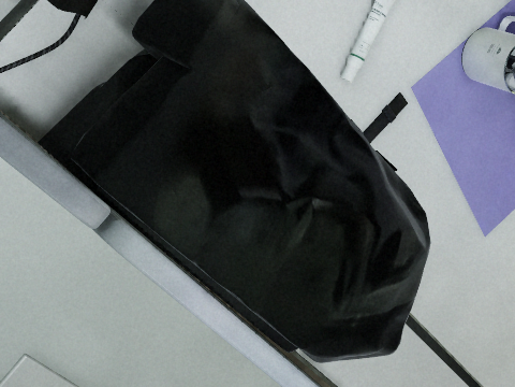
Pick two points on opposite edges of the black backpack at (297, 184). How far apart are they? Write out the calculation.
True span ≈ 40.1 cm
Edge pixels: (137, 53), (419, 284)
Span in pixels = √((419 - 137)² + (284 - 53)²) = 365 px
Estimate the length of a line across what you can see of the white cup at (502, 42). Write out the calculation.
True span ≈ 11.4 cm
Edge pixels: (489, 84), (512, 16)
Span in pixels = √((512 - 489)² + (84 - 16)²) = 72 px
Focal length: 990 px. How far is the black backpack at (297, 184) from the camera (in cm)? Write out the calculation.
Depth = focal length · true span / span in pixels = 990 · 40.1 / 365 = 108.8 cm
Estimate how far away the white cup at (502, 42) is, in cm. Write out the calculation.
Depth = focal length · true span / span in pixels = 990 · 11.4 / 72 = 156.8 cm
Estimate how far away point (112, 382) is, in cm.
135.3
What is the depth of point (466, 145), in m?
1.580
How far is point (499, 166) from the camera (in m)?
1.637
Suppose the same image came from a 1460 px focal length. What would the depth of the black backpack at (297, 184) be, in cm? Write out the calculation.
Depth = focal length · true span / span in pixels = 1460 · 40.1 / 365 = 160.4 cm
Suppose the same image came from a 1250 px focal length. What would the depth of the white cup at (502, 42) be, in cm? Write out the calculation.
Depth = focal length · true span / span in pixels = 1250 · 11.4 / 72 = 197.9 cm
